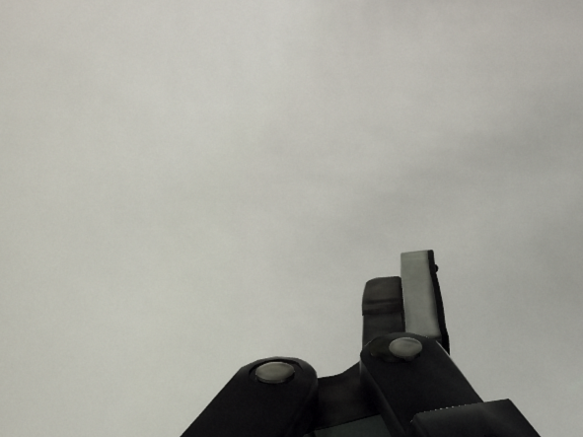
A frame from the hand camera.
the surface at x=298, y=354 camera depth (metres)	0.473
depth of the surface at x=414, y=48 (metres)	0.412
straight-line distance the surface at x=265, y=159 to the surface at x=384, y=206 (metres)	0.065
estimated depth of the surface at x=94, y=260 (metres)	0.465
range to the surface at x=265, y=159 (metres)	0.437
